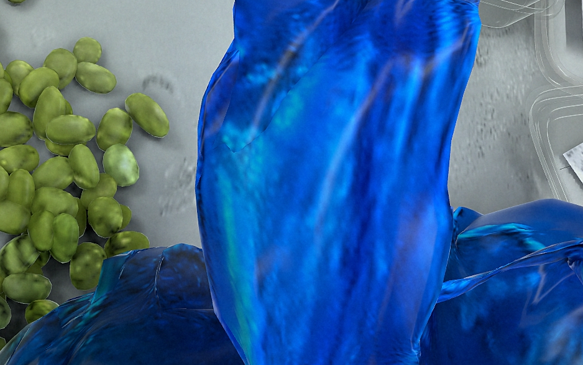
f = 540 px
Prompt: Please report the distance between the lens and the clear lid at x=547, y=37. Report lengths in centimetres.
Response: Approximately 42.4 centimetres.

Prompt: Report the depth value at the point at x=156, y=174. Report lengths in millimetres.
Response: Roughly 316 millimetres from the viewpoint.

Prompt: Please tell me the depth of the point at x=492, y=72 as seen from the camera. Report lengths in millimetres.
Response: Somewhere near 408 millimetres.

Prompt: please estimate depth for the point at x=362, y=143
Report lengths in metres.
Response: It's 0.109 metres away.

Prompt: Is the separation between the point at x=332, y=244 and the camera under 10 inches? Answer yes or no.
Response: yes

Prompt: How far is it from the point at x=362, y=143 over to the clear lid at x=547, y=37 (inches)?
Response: ~14.9 inches

